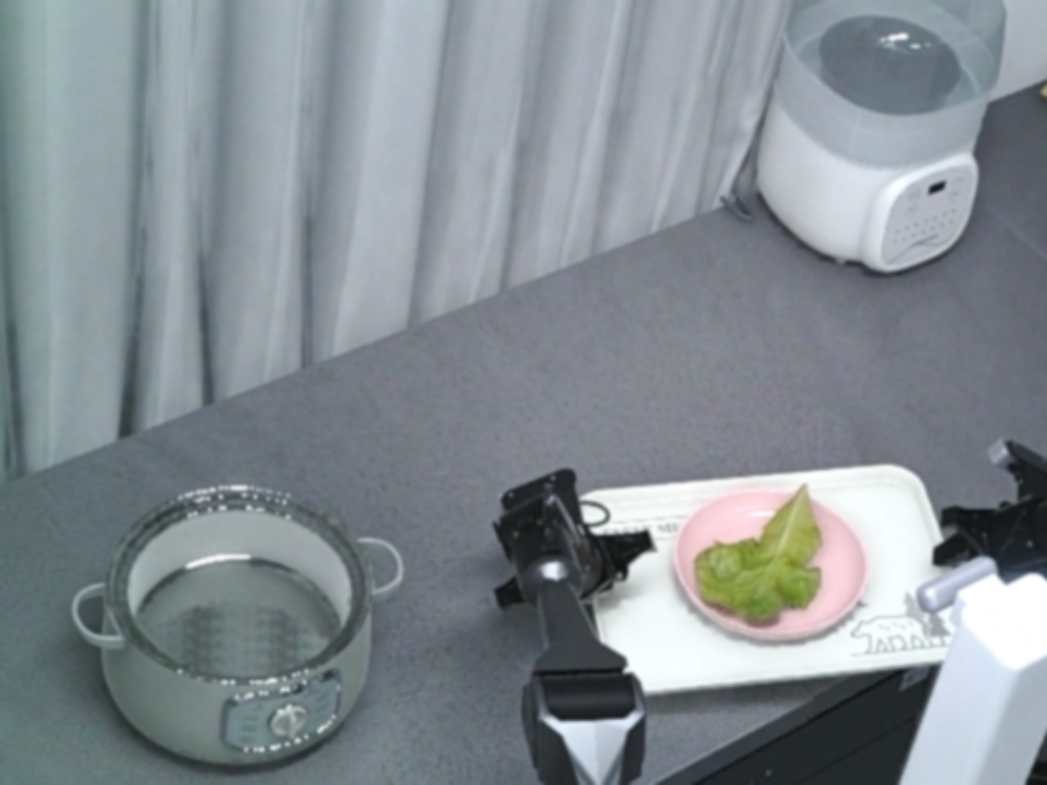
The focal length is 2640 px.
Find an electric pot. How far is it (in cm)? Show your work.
Location: (237, 636)
Edge pixels: (165, 748), (292, 495)
Span in pixels = sqrt((292 - 165)^2 + (748 - 495)^2) = 283 px
Real span ≈ 27.3 cm
Depth = focal length * real span / span in pixels = 2640 * 27.3 / 283 = 254.7 cm
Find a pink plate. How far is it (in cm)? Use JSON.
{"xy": [840, 573], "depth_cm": 270.1}
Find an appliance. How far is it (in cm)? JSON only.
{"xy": [877, 142], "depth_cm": 297.4}
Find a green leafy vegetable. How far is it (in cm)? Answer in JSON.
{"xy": [749, 580], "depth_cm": 266.8}
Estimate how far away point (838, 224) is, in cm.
306.1
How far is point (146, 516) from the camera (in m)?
2.493
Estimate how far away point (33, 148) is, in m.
2.404
